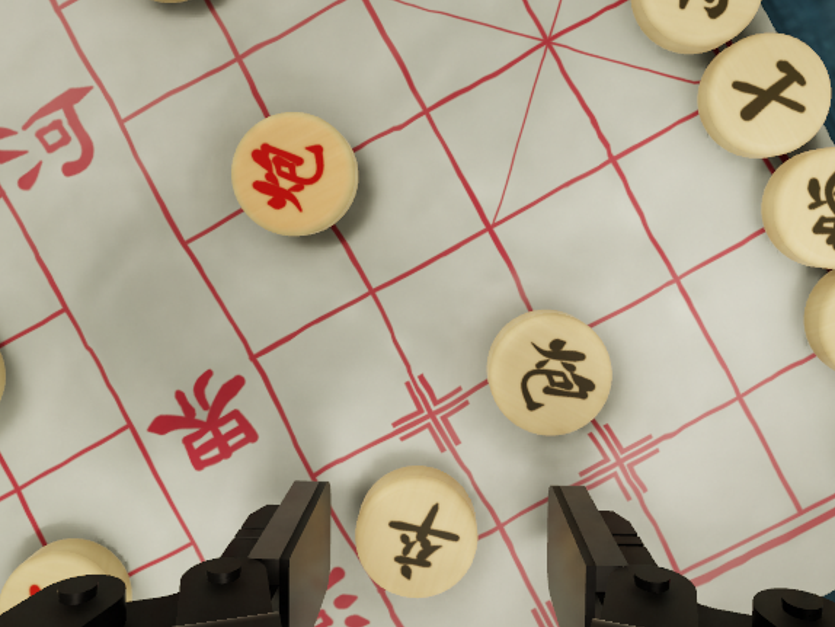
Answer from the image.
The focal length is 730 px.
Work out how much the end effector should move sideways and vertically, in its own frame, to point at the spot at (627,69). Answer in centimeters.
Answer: right by 4.0 centimeters, up by 9.6 centimeters
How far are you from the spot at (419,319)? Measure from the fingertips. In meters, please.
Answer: 0.045 meters
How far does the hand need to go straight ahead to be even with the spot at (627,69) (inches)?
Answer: 0.7 inches
